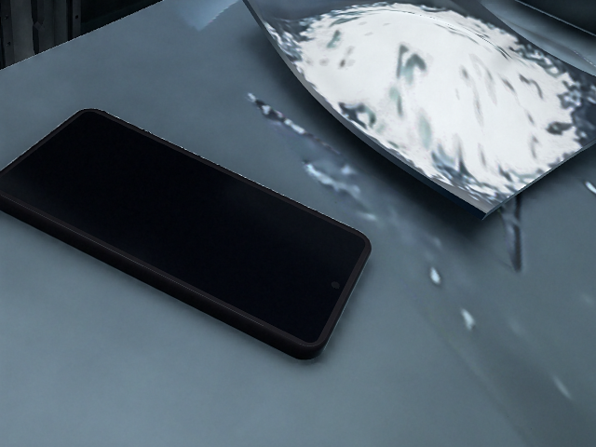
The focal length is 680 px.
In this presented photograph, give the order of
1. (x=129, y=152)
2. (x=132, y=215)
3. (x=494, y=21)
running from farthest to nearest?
(x=494, y=21) → (x=129, y=152) → (x=132, y=215)

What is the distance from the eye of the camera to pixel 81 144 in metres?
0.317

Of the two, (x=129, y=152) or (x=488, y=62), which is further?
(x=488, y=62)

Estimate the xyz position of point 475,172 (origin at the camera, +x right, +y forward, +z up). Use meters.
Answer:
(0.096, 0.365, 0.027)

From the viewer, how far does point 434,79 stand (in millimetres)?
382

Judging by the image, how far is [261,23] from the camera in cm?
39.9

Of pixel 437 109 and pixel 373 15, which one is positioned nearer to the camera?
pixel 437 109

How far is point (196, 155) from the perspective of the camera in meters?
0.330

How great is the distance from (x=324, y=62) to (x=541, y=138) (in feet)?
0.450

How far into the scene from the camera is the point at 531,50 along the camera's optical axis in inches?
18.25

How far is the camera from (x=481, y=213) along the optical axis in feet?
1.027

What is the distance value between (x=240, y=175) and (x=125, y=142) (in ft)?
0.190

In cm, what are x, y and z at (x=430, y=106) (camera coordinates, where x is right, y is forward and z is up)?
(7.4, 37.6, 6.5)

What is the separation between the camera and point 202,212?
304 millimetres

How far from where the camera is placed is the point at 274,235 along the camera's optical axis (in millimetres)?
305

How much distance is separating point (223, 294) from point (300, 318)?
0.107ft

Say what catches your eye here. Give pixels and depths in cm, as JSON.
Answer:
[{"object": "black smartphone", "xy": [244, 267], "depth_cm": 28.8}]

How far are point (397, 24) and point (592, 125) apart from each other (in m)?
0.134
